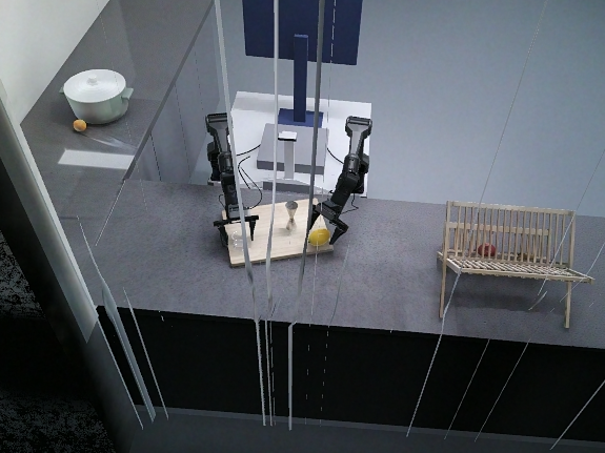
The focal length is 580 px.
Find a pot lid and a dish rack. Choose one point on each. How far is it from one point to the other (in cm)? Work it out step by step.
Pot lid: at (81, 86), depth ~ 252.7 cm
Dish rack: at (496, 261), depth ~ 198.6 cm
Offset in the image plane ~ 180.0 cm
Depth offset = 252.7 - 198.6 = 54.1 cm
Straight-line distance = sqrt(offset in the image plane**2 + depth offset**2) = sqrt(180.0**2 + 54.1**2) = 188.0 cm
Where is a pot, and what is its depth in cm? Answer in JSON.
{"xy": [100, 109], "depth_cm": 252.2}
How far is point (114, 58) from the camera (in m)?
2.977
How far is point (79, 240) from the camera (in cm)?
213.0
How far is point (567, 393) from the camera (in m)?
2.198
